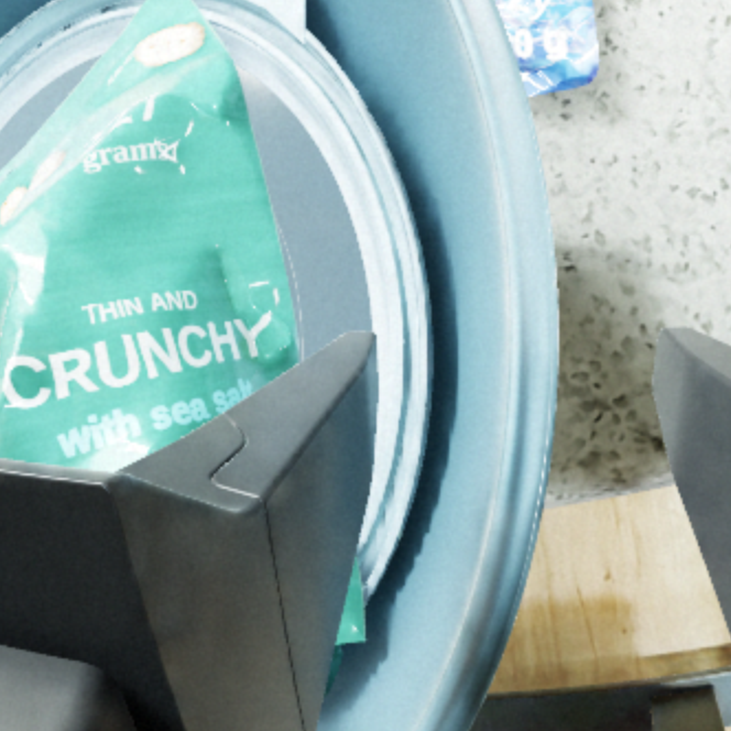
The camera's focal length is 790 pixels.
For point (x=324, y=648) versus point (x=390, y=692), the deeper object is point (x=390, y=692).
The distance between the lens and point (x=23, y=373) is 147 millimeters.
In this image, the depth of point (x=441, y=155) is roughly 163 millimeters.
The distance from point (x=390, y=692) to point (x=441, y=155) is 110 millimeters.
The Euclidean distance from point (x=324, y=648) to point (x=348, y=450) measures 23 millimeters.
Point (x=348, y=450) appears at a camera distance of 90 millimeters.
